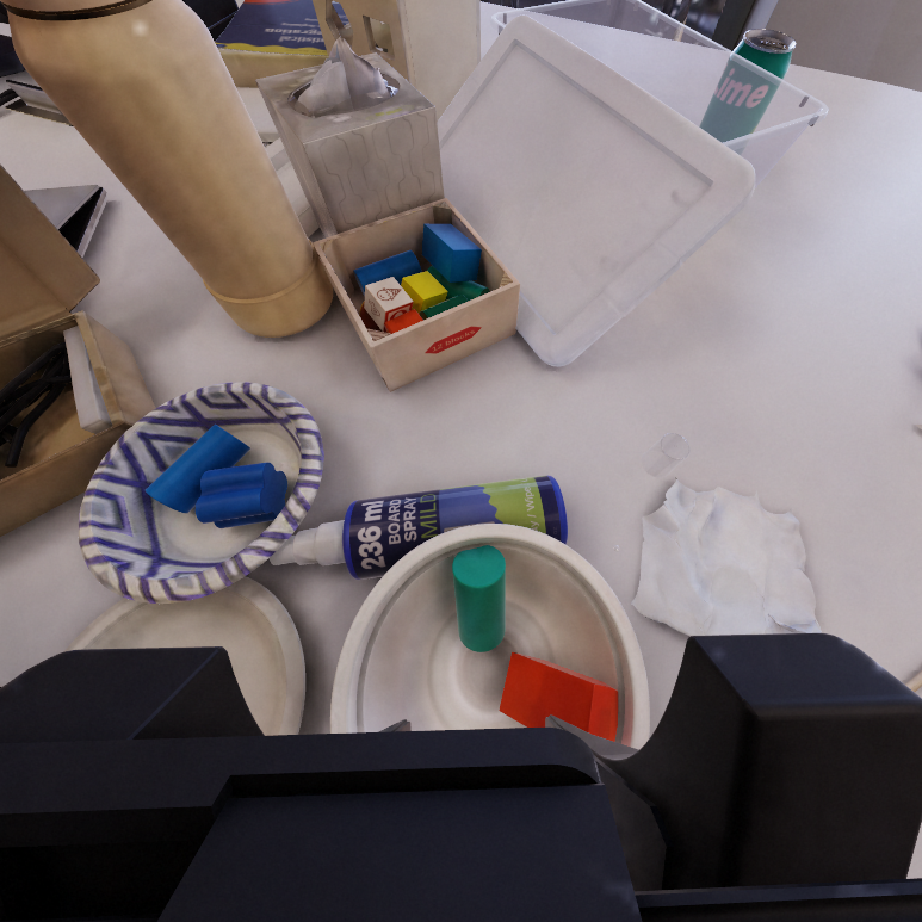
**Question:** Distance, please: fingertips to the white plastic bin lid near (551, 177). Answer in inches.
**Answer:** 16.0

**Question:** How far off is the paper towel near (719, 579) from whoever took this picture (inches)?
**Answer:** 10.2

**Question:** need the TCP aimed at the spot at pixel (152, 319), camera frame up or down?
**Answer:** up

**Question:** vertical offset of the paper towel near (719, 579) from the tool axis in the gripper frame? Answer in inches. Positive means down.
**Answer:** 1.1

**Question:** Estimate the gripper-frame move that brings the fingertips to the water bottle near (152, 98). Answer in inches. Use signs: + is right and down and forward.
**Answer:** -6.6, -10.1, 4.8

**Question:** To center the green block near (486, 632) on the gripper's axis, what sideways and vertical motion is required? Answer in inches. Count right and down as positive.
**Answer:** 0.1, 1.2

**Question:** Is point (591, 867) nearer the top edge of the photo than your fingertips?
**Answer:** no

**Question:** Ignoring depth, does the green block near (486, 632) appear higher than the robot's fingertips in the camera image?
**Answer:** yes

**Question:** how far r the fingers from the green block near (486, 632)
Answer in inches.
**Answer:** 3.4

